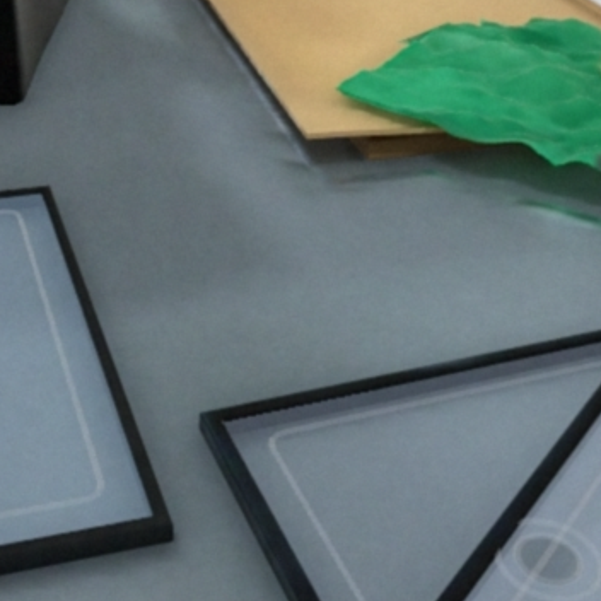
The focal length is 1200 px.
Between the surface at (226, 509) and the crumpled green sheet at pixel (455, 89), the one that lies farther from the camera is the crumpled green sheet at pixel (455, 89).
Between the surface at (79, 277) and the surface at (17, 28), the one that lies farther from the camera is the surface at (17, 28).
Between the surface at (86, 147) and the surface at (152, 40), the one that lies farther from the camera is the surface at (152, 40).
